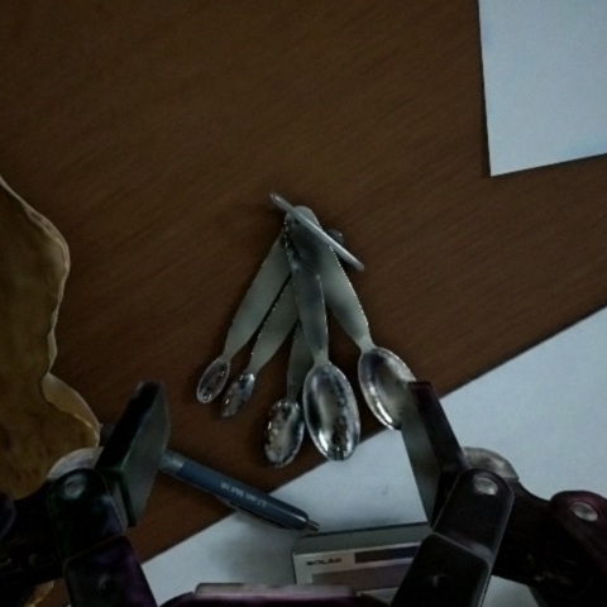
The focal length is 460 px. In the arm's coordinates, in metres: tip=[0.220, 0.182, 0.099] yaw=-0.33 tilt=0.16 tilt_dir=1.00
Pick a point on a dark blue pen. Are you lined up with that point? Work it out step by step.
Dark blue pen: pixel (285, 512)
Spot straight below the gripper: (281, 321)
Offset right in the picture ≈ 0.000 m
Offset up in the picture ≈ -0.105 m
Picture right, in the arm's axes = (cos(yaw), sin(yaw)) = (cos(-0.33), sin(-0.33)) = (0.946, -0.324)
Picture up, in the arm's axes = (-sin(yaw), cos(yaw)) = (0.324, 0.946)
Move = offset right × picture right + offset up × picture up = 0.000 × (0.946, -0.324) + (-0.105) × (0.324, 0.946) = (-0.034, -0.099) m
New position = tip + move = (0.220, 0.182) + (-0.034, -0.099) = (0.186, 0.083) m
Length of the move = √((-0.034)² + (-0.099)²) = 0.105 m
Lined up (within 0.02 m)? 0.105 ≥ 0.02, so no
